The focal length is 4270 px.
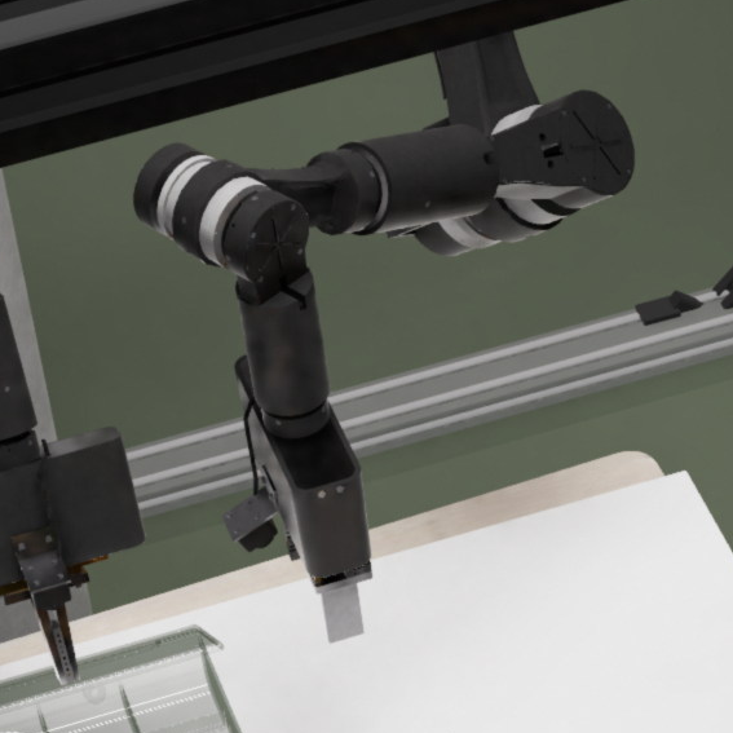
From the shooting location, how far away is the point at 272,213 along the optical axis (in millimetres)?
2577

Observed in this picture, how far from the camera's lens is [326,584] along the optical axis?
2.684 m

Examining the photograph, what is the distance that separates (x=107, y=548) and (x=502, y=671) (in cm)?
31.5

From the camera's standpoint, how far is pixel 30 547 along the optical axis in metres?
2.771

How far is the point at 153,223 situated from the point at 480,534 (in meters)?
0.512

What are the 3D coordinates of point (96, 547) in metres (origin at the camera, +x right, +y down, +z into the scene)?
(-0.176, 0.118, 2.784)

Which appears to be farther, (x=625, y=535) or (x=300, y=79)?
(x=625, y=535)

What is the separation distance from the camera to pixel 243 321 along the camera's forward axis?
262.4 cm

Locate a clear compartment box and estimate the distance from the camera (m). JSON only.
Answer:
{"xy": [167, 732], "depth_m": 2.893}

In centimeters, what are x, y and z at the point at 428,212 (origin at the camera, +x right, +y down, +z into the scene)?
(4.0, -9.8, 272.5)

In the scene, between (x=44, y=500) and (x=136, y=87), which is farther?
(x=44, y=500)

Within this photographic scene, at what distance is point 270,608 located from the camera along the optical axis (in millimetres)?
3012

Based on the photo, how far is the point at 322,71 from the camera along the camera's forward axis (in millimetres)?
1213

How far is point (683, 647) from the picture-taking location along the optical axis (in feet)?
9.628

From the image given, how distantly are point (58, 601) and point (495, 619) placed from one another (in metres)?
0.364

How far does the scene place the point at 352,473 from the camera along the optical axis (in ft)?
8.655

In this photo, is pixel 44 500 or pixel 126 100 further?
pixel 44 500

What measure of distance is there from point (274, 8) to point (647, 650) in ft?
5.836
